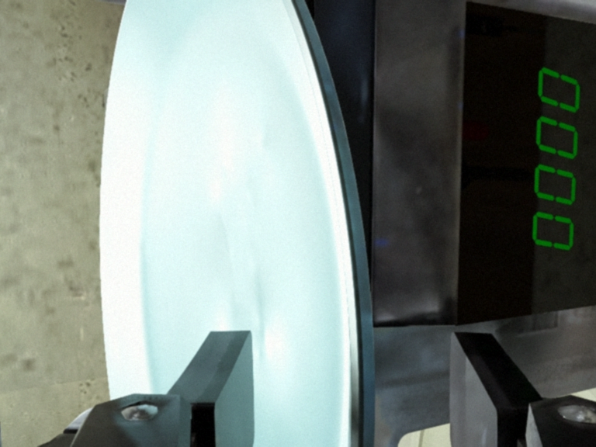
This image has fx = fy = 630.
The picture puts the point at (x=282, y=111) at a depth of 0.158 meters.
The horizontal and vertical correction to target the point at (x=282, y=111) is 0.017 meters to the left and 0.053 meters up.
Aiming the tool tip at the point at (x=312, y=30) without moving forward requires 0.007 meters to the left and 0.065 meters up.
Ignoring sideways offset, the point at (x=134, y=313) is ahead of the fingertips along the tool axis by 0.171 meters.
From where the picture was taken, the point at (x=312, y=30) is about 0.117 meters away.
Measured left/right from the fingertips, the point at (x=134, y=313) sits 0.096 meters to the left.
